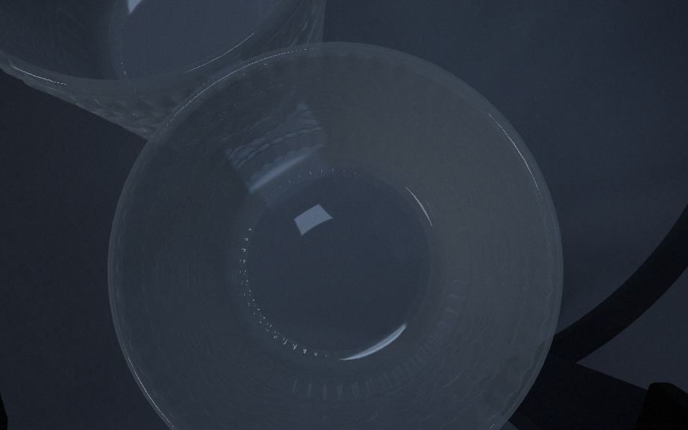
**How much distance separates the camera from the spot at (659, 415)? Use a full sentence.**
The camera sees the spot at (659, 415) at a depth of 0.102 m.

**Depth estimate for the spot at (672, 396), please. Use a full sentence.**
From the viewpoint of this photo, the spot at (672, 396) is 0.099 m away.

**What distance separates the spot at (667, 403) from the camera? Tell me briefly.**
The spot at (667, 403) sits 0.100 m from the camera.

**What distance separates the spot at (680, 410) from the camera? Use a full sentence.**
Judging by eye, the spot at (680, 410) is 0.096 m from the camera.

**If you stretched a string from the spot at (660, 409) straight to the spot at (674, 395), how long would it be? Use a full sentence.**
The spot at (660, 409) and the spot at (674, 395) are 0.004 m apart.

